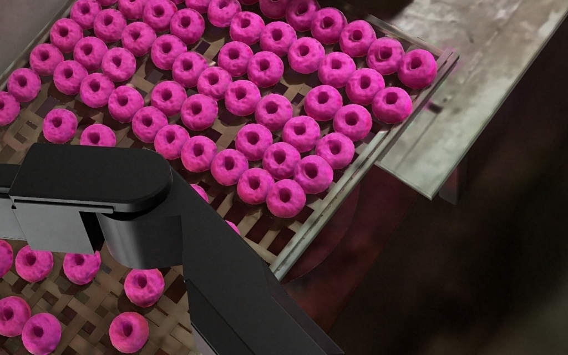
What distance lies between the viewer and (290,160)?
1.119m

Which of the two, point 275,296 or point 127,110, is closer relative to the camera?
point 275,296

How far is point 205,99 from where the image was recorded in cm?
118.4

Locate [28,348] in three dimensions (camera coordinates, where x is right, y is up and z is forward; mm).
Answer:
(-367, -244, 1098)

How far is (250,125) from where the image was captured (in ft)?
3.788

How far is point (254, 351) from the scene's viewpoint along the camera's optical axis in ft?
2.234

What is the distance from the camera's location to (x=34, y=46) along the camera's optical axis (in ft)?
4.293

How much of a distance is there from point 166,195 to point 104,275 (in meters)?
0.378

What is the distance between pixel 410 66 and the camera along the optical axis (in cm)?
114.0

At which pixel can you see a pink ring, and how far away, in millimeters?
[46, 331], 1093 millimeters

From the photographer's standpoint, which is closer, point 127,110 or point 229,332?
point 229,332

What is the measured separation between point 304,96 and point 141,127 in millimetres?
258

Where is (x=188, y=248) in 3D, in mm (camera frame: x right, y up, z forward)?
(-95, -70, 764)

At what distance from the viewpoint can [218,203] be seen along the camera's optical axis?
154.6 centimetres

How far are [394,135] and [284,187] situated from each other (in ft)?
0.583

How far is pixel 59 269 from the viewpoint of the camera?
1150 mm

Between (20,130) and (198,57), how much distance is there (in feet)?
1.050
